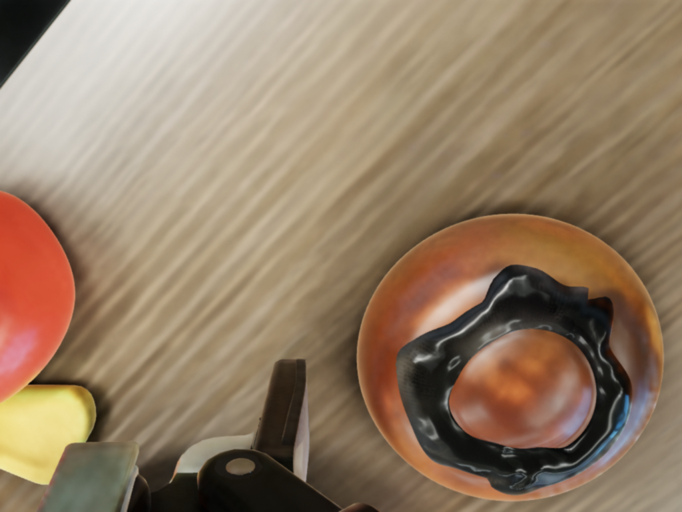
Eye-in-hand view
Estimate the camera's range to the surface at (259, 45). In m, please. 0.164 m
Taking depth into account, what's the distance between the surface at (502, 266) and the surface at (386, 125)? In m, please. 0.041 m
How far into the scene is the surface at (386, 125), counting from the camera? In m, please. 0.168 m
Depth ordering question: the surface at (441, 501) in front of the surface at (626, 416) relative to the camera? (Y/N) N
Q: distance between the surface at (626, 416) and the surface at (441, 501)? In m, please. 0.059 m
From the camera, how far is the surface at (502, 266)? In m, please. 0.151 m
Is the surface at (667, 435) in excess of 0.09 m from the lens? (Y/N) Y
